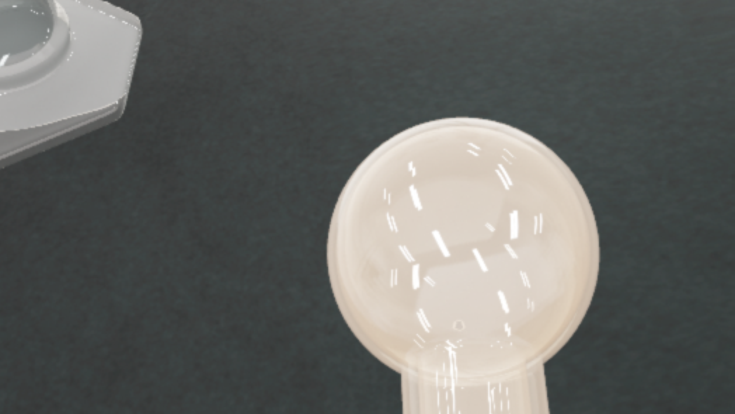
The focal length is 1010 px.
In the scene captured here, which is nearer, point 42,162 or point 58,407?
point 58,407

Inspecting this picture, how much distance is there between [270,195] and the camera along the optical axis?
22.4cm

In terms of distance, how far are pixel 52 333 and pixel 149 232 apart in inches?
1.18

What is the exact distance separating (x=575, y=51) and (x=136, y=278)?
0.393ft

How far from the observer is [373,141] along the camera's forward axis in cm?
23.3

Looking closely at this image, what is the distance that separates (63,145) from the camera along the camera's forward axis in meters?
0.24

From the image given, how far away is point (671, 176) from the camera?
22.2cm

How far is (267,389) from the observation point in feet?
0.63

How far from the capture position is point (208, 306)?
0.21 m

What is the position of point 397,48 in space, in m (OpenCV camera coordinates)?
(0.008, -0.040, 0.253)

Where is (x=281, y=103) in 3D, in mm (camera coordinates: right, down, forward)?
(-21, -25, 242)

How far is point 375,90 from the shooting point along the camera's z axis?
244mm

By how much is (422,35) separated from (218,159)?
6.3 centimetres

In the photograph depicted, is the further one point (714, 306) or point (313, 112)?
point (313, 112)

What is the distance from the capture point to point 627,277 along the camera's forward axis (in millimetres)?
205

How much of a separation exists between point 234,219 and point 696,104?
11.1 cm

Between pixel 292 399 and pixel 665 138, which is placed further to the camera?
pixel 665 138

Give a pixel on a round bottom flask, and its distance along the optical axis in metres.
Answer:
[484, 261], 0.157 metres
